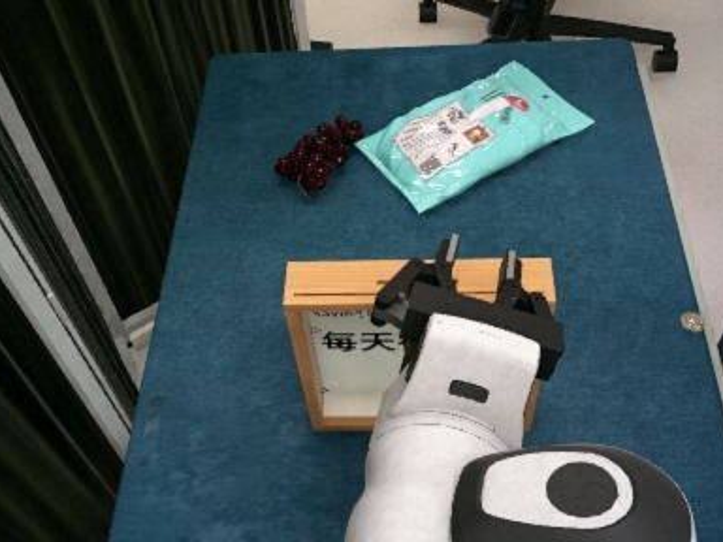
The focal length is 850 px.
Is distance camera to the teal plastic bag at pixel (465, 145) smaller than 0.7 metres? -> Nope
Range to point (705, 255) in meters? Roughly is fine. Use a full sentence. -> From the look of it, point (705, 255) is 1.9 metres from the camera.
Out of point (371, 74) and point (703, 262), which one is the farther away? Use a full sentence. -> Depth comparison of point (371, 74) and point (703, 262): the farther is point (703, 262).
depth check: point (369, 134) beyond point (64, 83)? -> Nope
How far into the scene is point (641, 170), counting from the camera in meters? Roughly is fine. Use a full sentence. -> The depth of point (641, 170) is 1.1 metres.
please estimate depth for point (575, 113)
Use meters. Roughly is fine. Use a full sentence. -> In camera coordinates, point (575, 113) has a depth of 1.2 metres.
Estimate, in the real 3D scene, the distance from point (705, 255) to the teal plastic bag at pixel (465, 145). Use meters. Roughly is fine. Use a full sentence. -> The distance of point (705, 255) from the teal plastic bag at pixel (465, 145) is about 1.1 metres.
